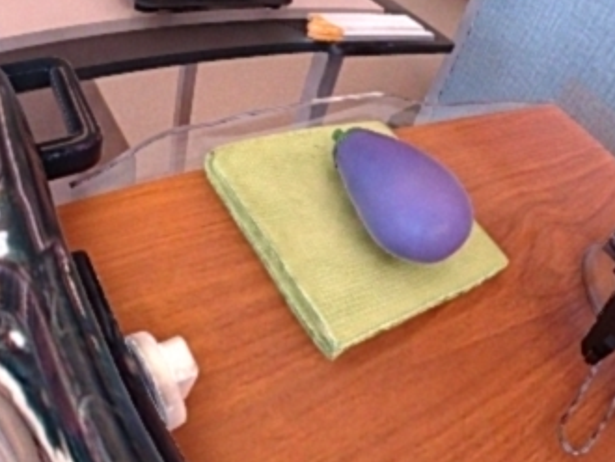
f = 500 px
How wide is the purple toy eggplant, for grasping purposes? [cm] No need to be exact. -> 4 cm
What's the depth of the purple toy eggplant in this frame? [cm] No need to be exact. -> 16 cm
